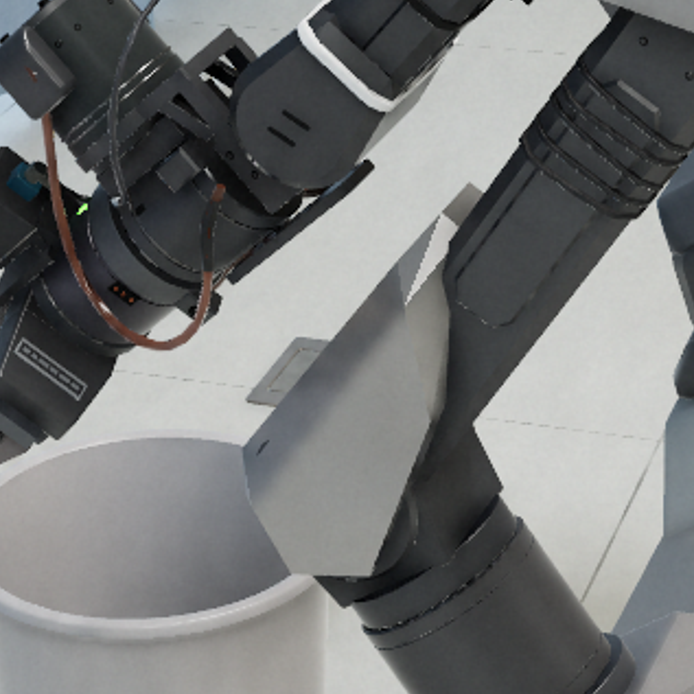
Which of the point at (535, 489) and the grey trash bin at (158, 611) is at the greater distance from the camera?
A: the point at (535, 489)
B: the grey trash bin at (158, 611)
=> A
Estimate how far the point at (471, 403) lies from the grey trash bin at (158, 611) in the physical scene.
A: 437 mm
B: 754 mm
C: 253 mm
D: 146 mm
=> B
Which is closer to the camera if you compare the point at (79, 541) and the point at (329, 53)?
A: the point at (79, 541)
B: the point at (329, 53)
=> B
